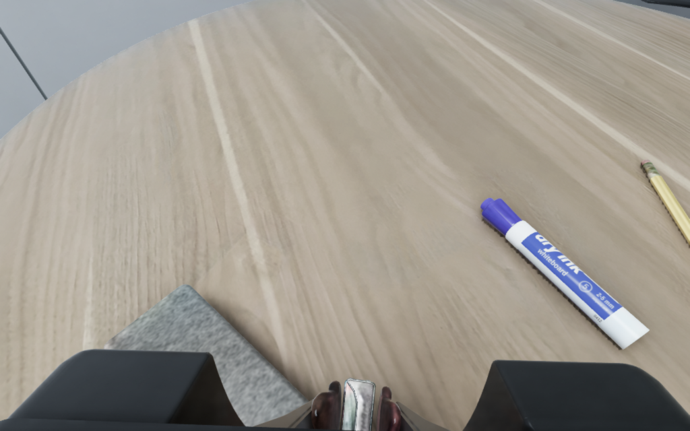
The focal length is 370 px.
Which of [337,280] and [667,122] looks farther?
[667,122]

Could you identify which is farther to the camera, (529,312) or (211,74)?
(211,74)

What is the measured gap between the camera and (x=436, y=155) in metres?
0.332

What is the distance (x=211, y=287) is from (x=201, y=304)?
4.1cm

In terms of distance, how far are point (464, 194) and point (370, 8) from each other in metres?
0.394

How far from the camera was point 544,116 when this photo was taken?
372 millimetres

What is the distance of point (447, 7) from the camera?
0.558m

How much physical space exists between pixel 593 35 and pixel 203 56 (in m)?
0.504

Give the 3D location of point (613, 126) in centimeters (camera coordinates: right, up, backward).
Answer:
(25.8, 8.6, -36.0)

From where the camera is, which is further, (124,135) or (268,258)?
(124,135)

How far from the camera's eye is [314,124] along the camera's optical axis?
1.191 feet

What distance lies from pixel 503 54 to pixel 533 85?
76 mm

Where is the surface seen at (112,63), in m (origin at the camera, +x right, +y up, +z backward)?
(-0.278, 0.181, -0.446)

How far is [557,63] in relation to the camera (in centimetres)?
44.3

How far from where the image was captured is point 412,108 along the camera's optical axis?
0.381m

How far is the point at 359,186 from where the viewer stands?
0.306 metres

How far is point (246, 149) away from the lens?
1.110ft
